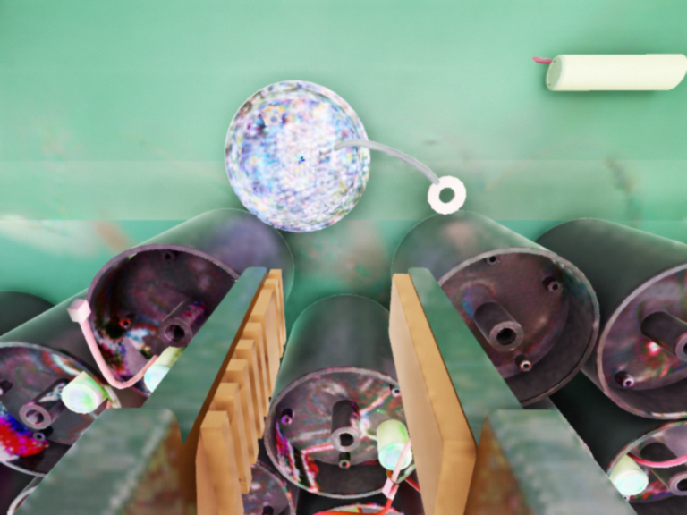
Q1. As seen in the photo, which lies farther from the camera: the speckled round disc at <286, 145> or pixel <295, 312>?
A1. Pixel <295, 312>

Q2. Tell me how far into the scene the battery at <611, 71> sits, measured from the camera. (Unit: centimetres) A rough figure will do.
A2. 17 cm

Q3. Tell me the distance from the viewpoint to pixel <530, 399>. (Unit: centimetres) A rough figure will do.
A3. 15 cm

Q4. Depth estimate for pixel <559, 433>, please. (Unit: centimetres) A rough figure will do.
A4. 3 cm

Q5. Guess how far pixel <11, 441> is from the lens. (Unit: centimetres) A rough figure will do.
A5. 17 cm

